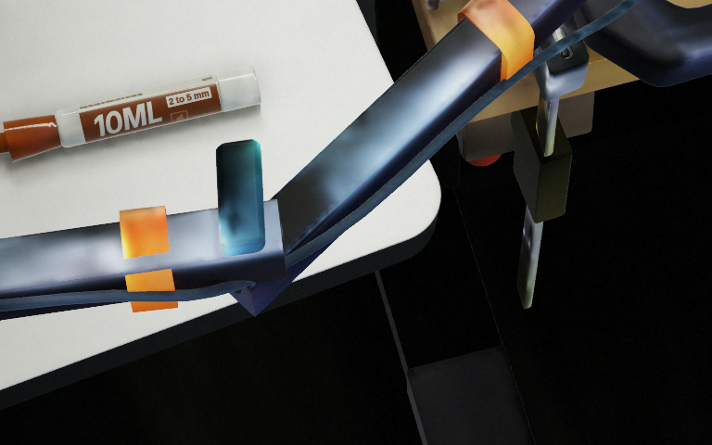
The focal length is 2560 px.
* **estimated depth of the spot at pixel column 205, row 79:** 115.1 centimeters
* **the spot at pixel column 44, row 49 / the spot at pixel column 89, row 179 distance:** 7.0 centimeters
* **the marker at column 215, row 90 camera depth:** 114.8 centimeters
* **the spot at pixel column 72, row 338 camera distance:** 111.7 centimeters
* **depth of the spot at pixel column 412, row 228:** 113.8 centimeters
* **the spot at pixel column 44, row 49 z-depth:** 117.6 centimeters
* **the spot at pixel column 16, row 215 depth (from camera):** 114.2 centimeters
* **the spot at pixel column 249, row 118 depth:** 116.1 centimeters
